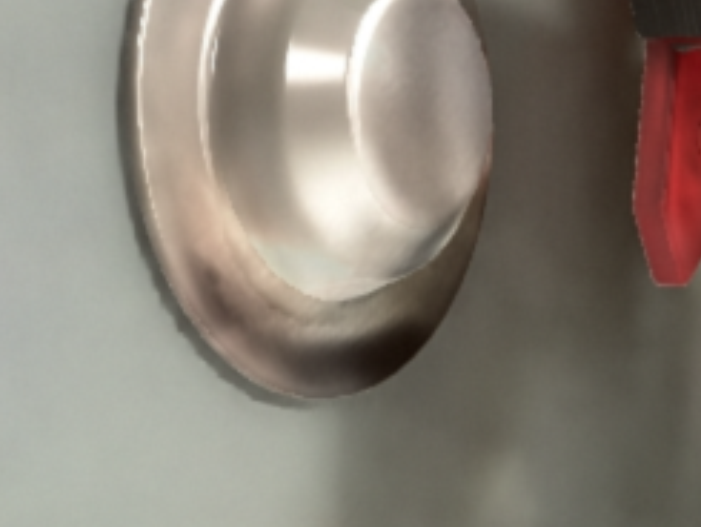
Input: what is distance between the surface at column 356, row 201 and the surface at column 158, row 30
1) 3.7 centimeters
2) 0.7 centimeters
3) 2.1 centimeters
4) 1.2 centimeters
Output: 1
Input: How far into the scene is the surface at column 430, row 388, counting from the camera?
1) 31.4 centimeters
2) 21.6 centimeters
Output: 1
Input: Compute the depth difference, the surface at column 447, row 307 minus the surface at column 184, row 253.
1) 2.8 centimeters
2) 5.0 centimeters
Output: 2
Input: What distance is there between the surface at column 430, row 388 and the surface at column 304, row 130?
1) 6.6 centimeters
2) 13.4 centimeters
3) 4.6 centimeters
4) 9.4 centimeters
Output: 1
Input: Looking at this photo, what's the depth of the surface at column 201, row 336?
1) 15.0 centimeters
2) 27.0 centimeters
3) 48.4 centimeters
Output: 2
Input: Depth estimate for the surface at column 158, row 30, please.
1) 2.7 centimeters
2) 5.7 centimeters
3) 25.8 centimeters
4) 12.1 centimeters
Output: 3
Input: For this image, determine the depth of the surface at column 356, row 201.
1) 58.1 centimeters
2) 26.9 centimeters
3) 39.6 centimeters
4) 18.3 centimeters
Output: 2
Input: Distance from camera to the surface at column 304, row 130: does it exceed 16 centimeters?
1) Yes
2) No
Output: 1
